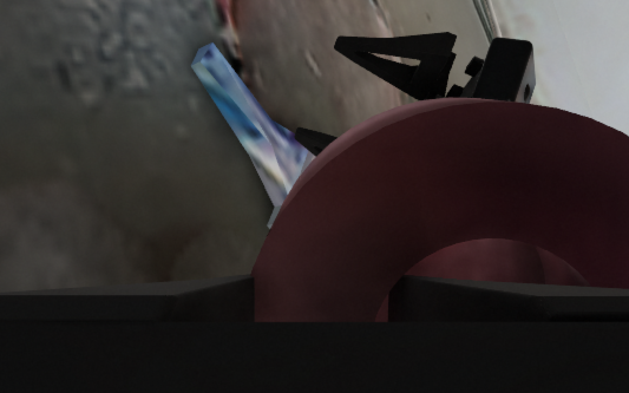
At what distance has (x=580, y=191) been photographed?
11.8 cm

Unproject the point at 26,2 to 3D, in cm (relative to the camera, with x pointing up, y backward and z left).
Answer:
(12.1, -45.2, 18.0)

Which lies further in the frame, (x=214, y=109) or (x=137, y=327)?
(x=214, y=109)

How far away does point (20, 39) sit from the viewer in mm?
443

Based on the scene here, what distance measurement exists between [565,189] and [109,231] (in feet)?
1.275

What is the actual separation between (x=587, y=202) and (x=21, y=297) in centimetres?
8.9

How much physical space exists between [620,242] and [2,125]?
38.2 cm

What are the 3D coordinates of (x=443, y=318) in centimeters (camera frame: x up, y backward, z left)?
(-1.5, -9.4, -1.6)

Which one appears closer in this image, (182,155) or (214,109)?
(182,155)

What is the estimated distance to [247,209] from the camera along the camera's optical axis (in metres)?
0.579

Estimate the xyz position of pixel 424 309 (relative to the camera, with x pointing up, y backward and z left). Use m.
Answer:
(-0.016, -0.105, -0.016)

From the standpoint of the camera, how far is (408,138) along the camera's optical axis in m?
0.118

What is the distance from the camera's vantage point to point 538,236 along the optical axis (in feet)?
0.392

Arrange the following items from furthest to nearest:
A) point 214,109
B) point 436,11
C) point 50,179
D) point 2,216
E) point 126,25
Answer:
point 436,11 → point 214,109 → point 126,25 → point 50,179 → point 2,216

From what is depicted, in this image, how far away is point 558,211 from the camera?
11.9 cm

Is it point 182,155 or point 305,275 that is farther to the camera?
point 182,155

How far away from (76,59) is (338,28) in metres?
0.344

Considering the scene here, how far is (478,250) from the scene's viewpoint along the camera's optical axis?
161mm

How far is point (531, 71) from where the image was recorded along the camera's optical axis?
408 millimetres

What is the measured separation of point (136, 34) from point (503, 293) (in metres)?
0.490

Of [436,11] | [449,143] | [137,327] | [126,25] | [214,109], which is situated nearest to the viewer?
[137,327]

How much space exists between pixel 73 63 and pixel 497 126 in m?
0.407

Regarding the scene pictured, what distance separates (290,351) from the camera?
5.6cm
